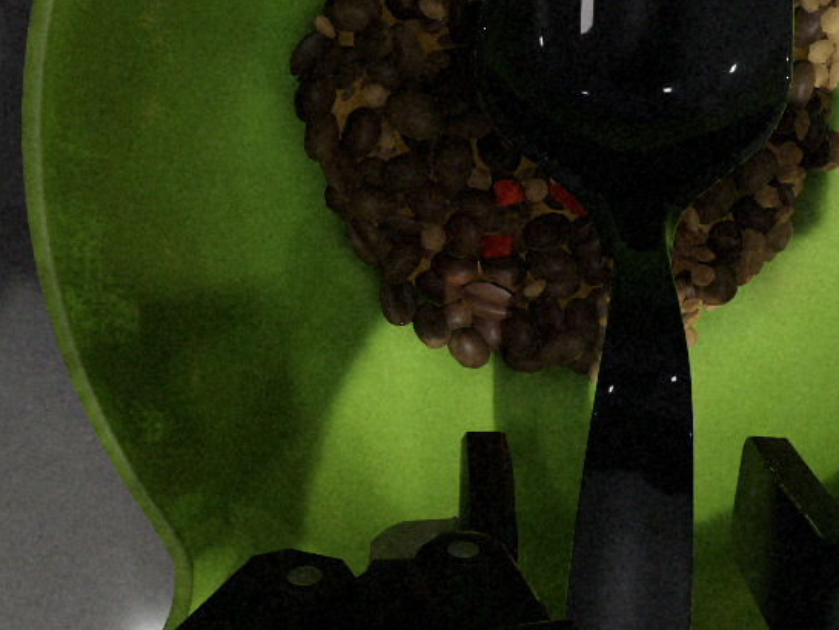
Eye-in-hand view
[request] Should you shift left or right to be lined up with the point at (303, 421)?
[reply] Left
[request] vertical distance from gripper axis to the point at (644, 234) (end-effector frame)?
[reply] Up 1.5 inches
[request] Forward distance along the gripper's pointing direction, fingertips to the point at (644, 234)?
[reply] ~0.9 inches
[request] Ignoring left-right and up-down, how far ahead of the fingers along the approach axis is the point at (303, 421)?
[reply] ~1.6 inches
